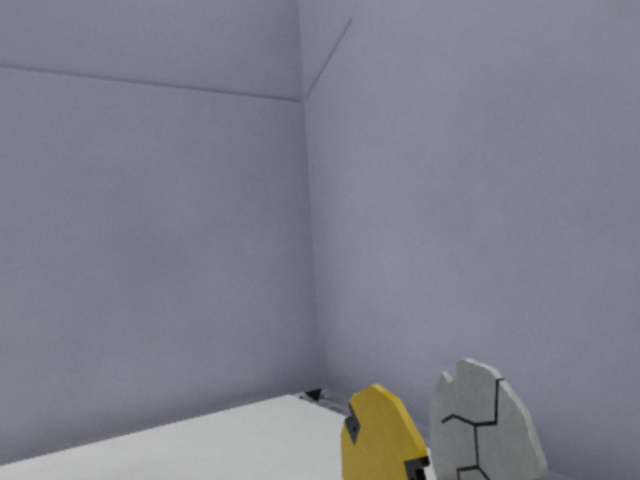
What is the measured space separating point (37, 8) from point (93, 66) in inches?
2.98

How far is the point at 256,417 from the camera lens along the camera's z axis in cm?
66.3

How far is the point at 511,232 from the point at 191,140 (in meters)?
0.421

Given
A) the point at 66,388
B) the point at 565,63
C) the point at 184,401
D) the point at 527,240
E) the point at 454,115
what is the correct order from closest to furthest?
the point at 565,63 → the point at 527,240 → the point at 454,115 → the point at 66,388 → the point at 184,401

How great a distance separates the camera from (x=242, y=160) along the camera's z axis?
0.753 metres

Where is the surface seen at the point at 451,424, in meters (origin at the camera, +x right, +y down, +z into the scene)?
(0.090, 0.127, 0.360)

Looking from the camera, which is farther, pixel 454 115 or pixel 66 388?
pixel 66 388

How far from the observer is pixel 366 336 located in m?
0.707

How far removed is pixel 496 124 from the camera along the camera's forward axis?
1.688 ft

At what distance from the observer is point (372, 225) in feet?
2.248

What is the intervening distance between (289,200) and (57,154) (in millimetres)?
296

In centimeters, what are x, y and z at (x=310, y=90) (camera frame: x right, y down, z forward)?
(-1.1, -21.1, 79.2)

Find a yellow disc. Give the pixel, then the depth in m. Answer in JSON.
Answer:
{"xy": [389, 474], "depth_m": 0.299}

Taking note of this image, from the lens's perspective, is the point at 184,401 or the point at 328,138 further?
the point at 328,138

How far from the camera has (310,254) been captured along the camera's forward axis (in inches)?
31.72

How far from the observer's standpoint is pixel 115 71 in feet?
2.202

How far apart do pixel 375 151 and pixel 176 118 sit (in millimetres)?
253

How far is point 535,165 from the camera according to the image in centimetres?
48.0
